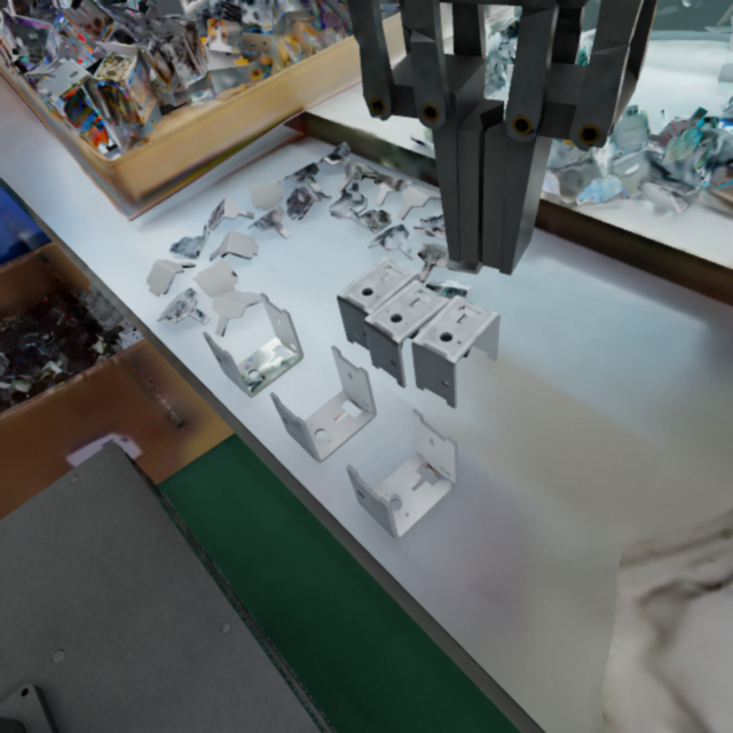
[request] Which one's further back, the spot at pixel 65,722 or the spot at pixel 724,657? Answer in a sentence.
[reply] It would be the spot at pixel 65,722.
[request] For this image, determine the depth of the shallow rectangular tray at 222,128. Answer in cm. Answer in a sentence.
[reply] The depth is 36.1cm.
[request] Is the spot at pixel 699,612 more remote from the camera than the spot at pixel 148,553? (Y/N)
[reply] N
[request] Tell me how far into the scene the spot at pixel 13,556 sits, measured from the camera. Answer in cm. Answer in a sentence.
[reply] The depth is 58.6cm.
[request] Where along the depth axis is the spot at pixel 357,119, counting from the camera? Answer in cm. Tell me briefly.
[reply] 37.6cm or so.
[request] Tell me if the spot at pixel 110,393 is nearer to the camera than 200cm. (Y/N)
[reply] Y
[request] If I drew a straight line from the shallow rectangular tray at 222,128 to the spot at pixel 65,722, how long would it be? Answer in cm. Tell me briefly.
[reply] About 51.1cm.
